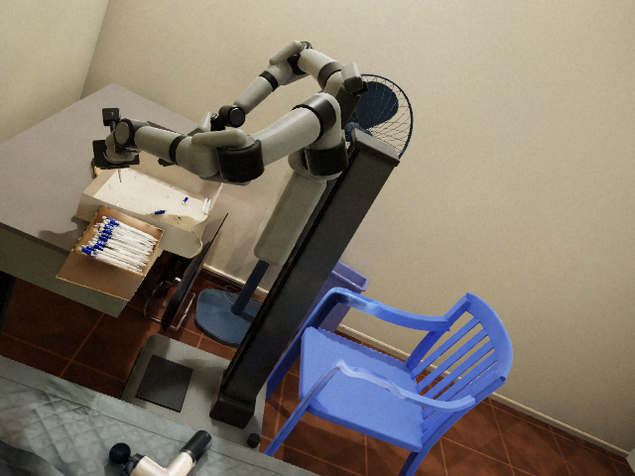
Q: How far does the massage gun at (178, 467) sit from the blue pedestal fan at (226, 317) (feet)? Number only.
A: 4.1
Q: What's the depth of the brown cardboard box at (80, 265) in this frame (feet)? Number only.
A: 4.1
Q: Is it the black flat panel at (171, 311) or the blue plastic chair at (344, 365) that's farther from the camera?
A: black flat panel
